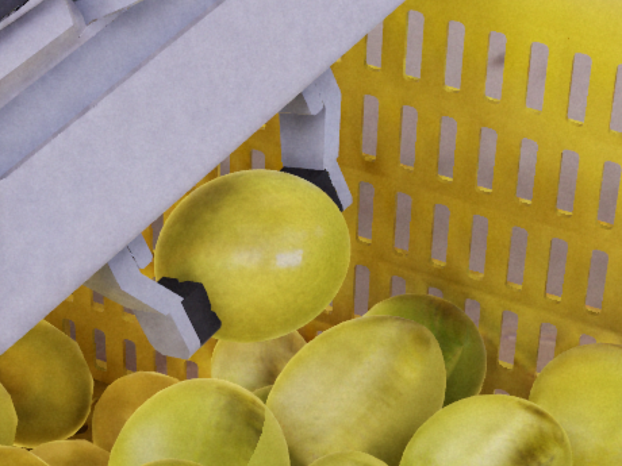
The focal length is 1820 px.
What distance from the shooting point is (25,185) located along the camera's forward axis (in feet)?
1.52

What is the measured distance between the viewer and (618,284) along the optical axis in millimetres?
657

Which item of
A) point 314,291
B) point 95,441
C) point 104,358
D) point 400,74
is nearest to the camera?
point 314,291

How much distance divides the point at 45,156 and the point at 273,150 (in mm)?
238

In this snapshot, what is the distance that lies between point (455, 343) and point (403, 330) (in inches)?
1.79

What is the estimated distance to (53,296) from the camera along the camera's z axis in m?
0.47

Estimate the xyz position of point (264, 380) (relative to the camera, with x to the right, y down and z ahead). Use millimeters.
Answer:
(-18, 56, 695)

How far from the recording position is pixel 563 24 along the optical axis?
612 millimetres

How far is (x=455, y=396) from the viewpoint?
2.172 ft

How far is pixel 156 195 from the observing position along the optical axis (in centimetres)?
49.2

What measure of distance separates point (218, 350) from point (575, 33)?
0.642ft

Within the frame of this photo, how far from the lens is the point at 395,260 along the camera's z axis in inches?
27.48

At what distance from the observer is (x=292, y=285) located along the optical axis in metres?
0.51

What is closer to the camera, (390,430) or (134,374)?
(390,430)

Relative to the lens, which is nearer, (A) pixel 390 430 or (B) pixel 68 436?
(A) pixel 390 430

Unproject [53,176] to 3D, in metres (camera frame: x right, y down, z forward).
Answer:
(-0.066, -0.015, 0.469)

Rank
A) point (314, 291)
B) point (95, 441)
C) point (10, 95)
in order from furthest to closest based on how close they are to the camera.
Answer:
point (95, 441)
point (314, 291)
point (10, 95)

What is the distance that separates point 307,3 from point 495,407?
0.14m

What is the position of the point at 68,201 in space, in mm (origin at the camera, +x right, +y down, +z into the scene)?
(-63, -8, 472)

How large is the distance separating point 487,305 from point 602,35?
0.13 metres

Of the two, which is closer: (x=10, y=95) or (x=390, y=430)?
(x=10, y=95)

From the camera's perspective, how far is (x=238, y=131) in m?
0.51
